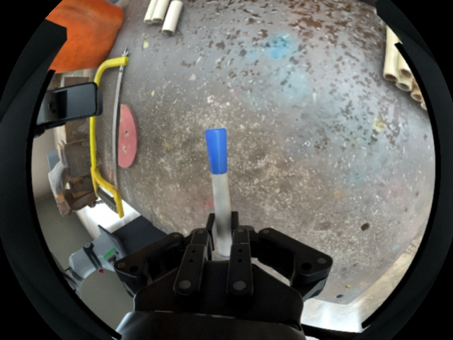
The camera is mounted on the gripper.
Estimate depth: the pink half disc @ (132, 141). Report lengths in inches.
11.5 inches
The pink half disc @ (132, 141), left or right of the fingertips, and how much in inches?
7.7 inches left
pointing at the short pale tube @ (164, 4): required horizontal and vertical move
Report lengths in inches.
4.4 inches left and 13.6 inches up
The short pale tube @ (164, 4) — depth in inches?
6.6 inches
